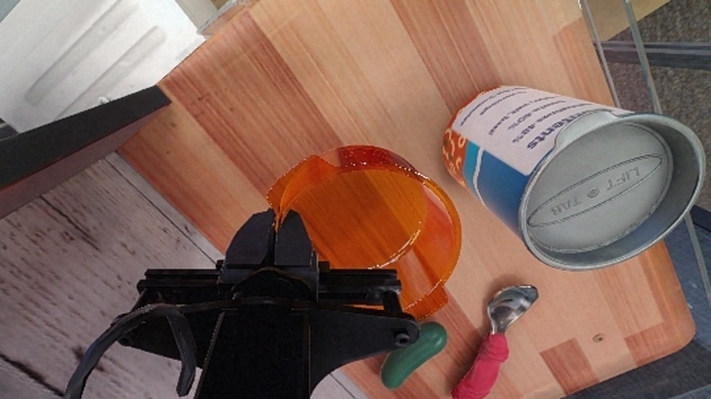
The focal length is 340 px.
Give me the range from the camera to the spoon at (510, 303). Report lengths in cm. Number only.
27.1

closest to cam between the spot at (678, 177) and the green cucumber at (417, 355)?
spot at (678, 177)

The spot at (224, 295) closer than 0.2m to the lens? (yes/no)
Yes

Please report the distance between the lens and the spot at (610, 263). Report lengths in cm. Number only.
15.5

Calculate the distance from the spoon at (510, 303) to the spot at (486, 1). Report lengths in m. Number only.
0.203

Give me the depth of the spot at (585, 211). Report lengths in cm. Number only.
15.1

